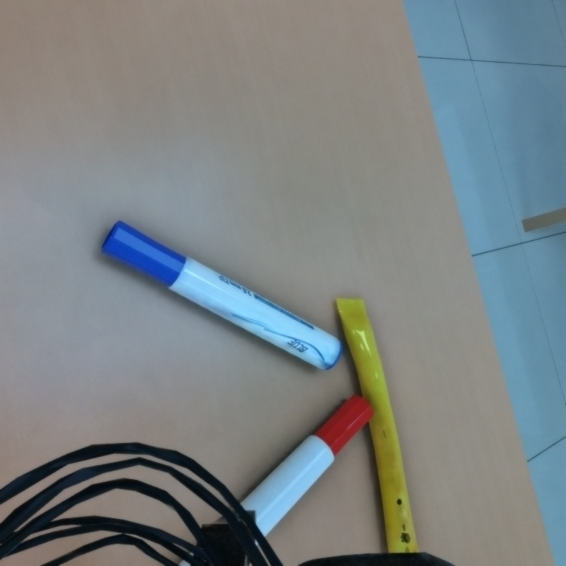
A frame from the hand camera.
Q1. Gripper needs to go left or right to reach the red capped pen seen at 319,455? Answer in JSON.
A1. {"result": "right"}

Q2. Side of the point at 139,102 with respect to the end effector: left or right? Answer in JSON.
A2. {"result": "left"}

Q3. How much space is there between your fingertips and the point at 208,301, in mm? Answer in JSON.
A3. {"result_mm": 114}

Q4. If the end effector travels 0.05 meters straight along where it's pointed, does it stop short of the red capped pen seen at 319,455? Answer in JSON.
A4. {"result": true}

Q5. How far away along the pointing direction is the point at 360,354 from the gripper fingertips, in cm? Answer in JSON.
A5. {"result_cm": 13.3}

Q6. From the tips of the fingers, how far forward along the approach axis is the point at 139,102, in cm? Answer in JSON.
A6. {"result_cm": 11.3}

